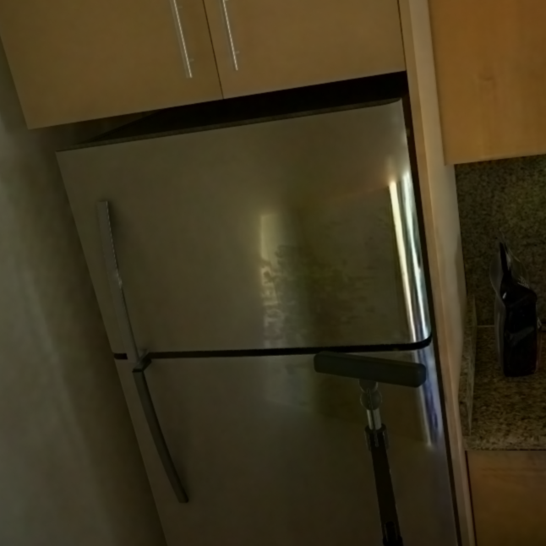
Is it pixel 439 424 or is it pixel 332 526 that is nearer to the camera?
pixel 439 424

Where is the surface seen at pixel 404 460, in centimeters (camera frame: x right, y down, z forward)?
(29.0, 41.2, 160.4)

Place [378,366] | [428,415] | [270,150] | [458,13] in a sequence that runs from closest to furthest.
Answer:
[378,366]
[270,150]
[428,415]
[458,13]

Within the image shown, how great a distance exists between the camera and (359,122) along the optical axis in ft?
4.459

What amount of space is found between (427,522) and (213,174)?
914 mm

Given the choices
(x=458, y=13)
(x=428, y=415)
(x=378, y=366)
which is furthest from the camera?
(x=458, y=13)

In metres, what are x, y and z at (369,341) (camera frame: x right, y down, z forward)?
(0.202, 0.144, 1.521)

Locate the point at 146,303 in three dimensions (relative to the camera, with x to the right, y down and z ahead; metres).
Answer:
(-0.285, 0.069, 1.649)

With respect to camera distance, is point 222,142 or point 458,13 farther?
point 458,13

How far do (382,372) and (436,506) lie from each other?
29.52 inches

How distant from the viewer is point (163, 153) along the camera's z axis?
1498 mm

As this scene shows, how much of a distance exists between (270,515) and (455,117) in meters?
1.064

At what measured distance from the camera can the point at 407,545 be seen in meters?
1.688

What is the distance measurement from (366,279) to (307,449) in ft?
1.478

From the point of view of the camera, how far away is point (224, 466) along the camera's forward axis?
1.757 meters

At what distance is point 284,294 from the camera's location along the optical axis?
1.537 m

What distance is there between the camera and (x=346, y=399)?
1.589 m

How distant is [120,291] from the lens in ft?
5.250

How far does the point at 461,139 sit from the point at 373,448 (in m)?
0.984

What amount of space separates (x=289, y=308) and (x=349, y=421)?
293 mm

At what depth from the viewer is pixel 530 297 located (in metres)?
1.860

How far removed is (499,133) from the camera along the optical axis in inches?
68.23

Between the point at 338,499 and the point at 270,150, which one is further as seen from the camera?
the point at 338,499
